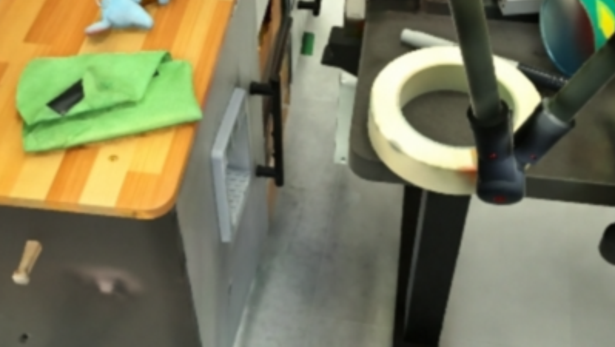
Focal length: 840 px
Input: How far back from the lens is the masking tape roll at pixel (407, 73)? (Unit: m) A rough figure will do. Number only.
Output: 0.56
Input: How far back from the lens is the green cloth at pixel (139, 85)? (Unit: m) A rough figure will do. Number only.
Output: 0.79
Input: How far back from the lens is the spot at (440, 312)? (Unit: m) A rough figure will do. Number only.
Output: 1.15
